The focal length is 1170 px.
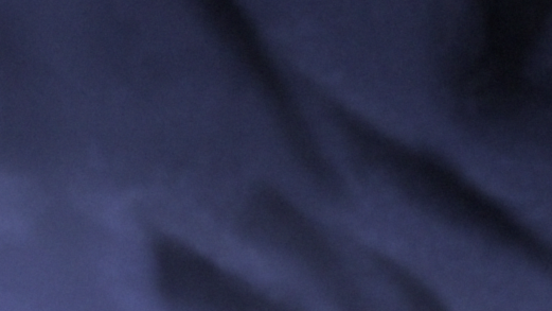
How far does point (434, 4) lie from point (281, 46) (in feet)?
0.060

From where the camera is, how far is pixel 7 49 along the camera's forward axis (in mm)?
134

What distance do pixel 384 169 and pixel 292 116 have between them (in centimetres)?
1.2

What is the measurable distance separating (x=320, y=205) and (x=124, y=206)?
27 millimetres

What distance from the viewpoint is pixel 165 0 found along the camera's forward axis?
127 millimetres

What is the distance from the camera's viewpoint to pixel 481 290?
5.39 inches

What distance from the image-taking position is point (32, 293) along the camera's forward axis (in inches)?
6.74

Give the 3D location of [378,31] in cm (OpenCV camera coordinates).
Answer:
(1.0, -1.2, 11.6)

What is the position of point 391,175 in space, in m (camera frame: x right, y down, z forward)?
(0.013, 0.002, 0.131)

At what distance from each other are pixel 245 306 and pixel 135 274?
0.051 feet

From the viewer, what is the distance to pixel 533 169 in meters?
0.120

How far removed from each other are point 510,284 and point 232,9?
44 mm

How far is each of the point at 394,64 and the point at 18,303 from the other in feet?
0.265

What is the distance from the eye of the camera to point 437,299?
5.74 inches

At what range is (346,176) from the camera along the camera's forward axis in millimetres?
134

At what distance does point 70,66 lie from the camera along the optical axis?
13.4cm

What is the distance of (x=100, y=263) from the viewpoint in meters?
0.160

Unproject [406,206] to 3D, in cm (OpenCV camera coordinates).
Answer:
(1.5, 0.6, 13.3)
